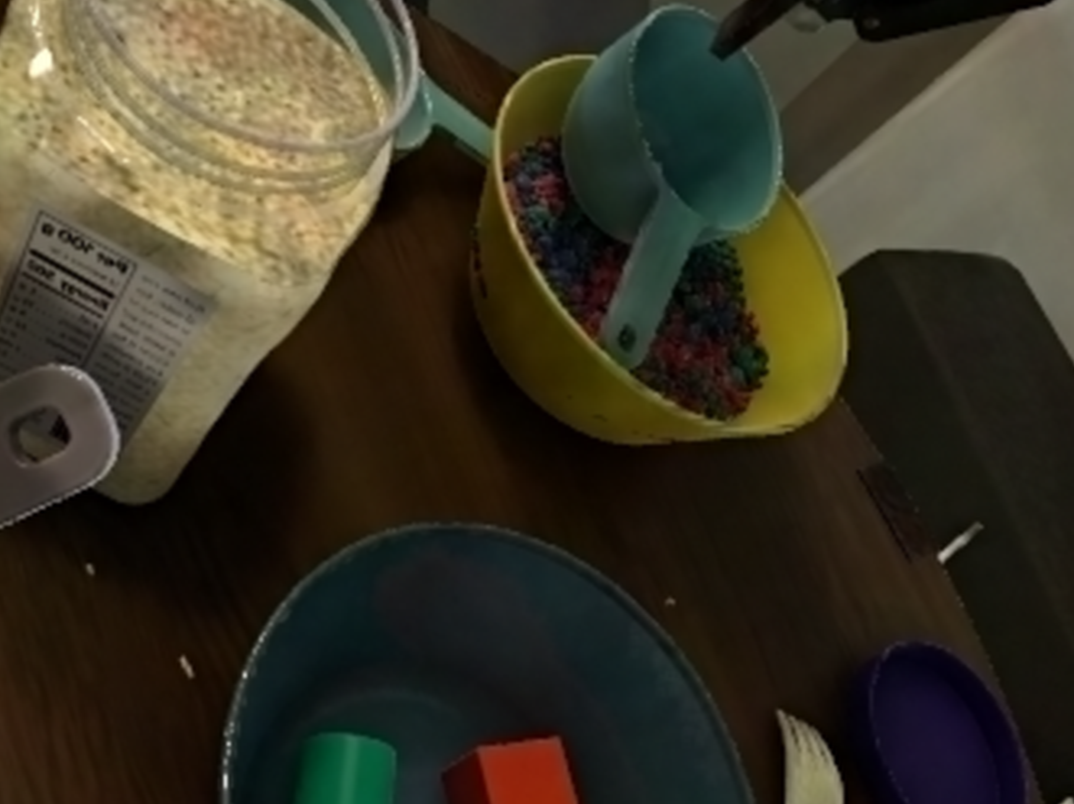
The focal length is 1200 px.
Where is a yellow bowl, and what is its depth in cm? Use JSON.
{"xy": [533, 345], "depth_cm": 44.8}
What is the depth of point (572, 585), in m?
0.377
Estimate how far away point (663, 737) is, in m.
0.384
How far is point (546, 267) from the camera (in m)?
0.488
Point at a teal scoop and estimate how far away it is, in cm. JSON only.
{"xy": [637, 166], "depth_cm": 44.5}
